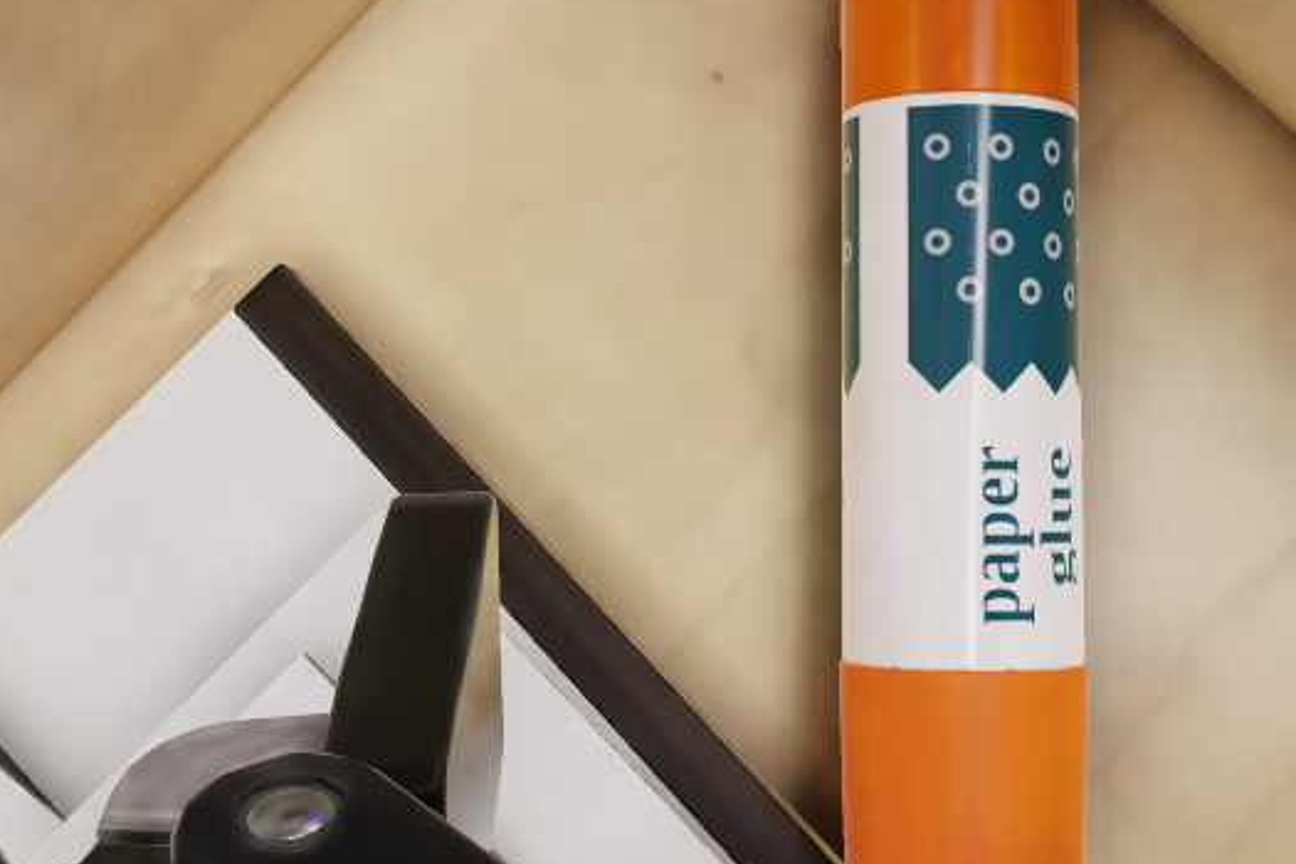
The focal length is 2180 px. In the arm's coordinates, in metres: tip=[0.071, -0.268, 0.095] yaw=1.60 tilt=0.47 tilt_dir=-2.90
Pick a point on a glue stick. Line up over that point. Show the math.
Glue stick: at (959, 169)
Where the gripper would land: (1014, 521)
Gap right in the image ≈ -0.006 m
Gap up in the image ≈ 0.038 m
Image right, in the arm's axes = (cos(yaw), sin(yaw)) = (cos(1.60), sin(1.60)) = (-0.029, 1.000)
Image up, in the arm's axes = (-sin(yaw), cos(yaw)) = (-1.000, -0.029)
Move = gap right · image right + gap up · image up = -0.006 · (-0.029, 1.000) + 0.038 · (-1.000, -0.029) = (-0.038, -0.007) m
Target = tip + move = (0.071, -0.268) + (-0.038, -0.007) = (0.033, -0.275) m
Distance to move = √((-0.038)² + (-0.007)²) = 0.039 m
Lined up before moving (within 0.02 m)? 0.039 ≥ 0.02, so no
